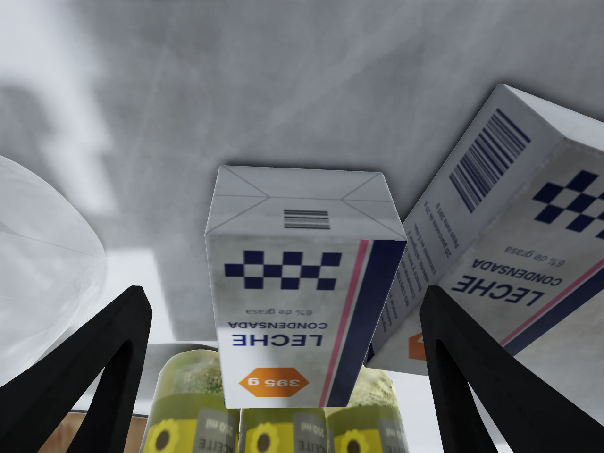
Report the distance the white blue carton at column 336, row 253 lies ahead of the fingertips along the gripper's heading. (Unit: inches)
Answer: 0.4 inches
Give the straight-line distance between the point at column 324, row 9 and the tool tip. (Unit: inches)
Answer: 3.3 inches
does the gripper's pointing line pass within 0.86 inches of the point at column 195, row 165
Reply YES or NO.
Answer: NO
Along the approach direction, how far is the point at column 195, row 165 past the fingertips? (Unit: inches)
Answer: 1.8 inches
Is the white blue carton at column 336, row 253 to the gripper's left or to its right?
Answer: Right
